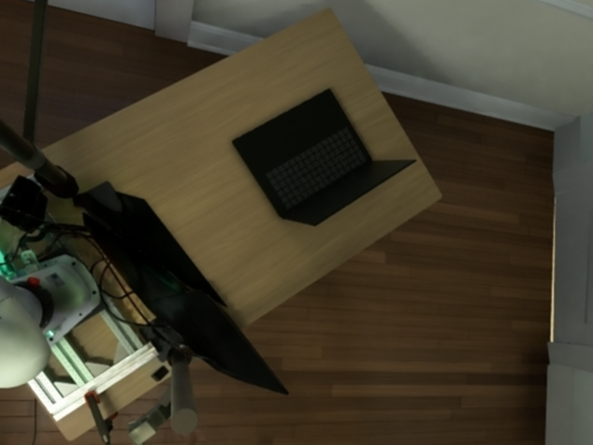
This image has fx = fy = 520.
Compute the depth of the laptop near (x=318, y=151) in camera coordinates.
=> About 1.5 m from the camera.
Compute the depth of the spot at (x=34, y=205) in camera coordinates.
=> About 1.2 m from the camera.
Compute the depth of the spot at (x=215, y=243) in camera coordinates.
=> About 1.4 m from the camera.
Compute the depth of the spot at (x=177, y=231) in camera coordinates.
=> About 1.4 m from the camera.
